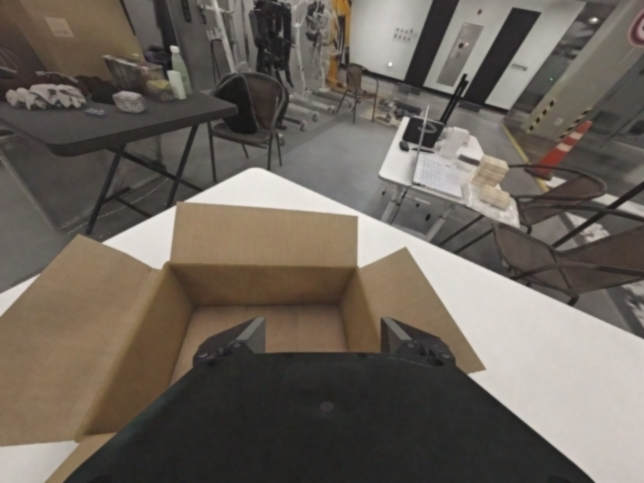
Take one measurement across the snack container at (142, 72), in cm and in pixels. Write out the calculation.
Actual span ≈ 14.2 cm
Opposite edges: (128, 90), (135, 59)
Span in the image = √((135 − 128)² + (90 − 59)²) = 32 px
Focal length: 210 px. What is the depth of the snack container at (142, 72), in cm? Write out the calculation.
Distance = focal length × actual span ÷ span in the image = 210 × 14.2 ÷ 32 = 93.2 cm
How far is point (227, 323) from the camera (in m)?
0.282
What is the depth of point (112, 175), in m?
1.180
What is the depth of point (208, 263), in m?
0.230
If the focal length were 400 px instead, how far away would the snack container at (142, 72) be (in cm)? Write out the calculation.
Distance = focal length × actual span ÷ span in the image = 400 × 14.2 ÷ 32 = 177.5 cm
